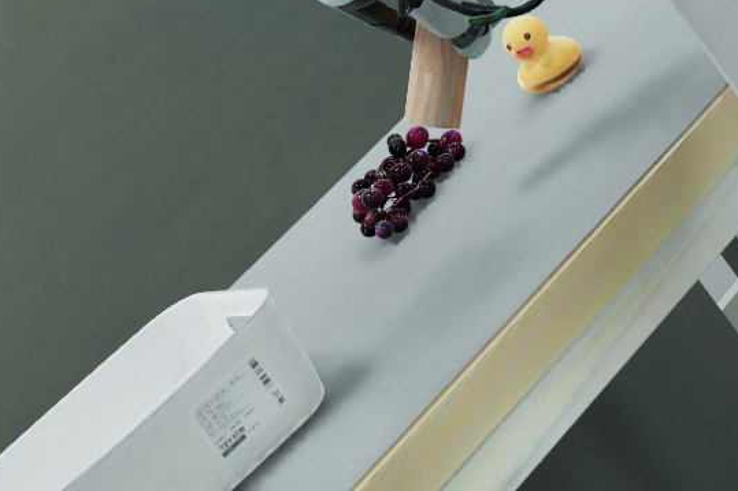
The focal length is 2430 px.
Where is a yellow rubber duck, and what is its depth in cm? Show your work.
Position in the image: (526, 33)
Edges: (528, 15), (558, 85)
Size in pixels = √((558 − 528)² + (85 − 15)²) = 76 px
Actual size ≈ 6.8 cm
Distance from the camera = focal length × actual size ÷ size in pixels = 2430 × 6.8 ÷ 76 = 217.4 cm
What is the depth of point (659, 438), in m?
2.746
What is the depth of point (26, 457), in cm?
193.2
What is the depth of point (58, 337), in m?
2.405
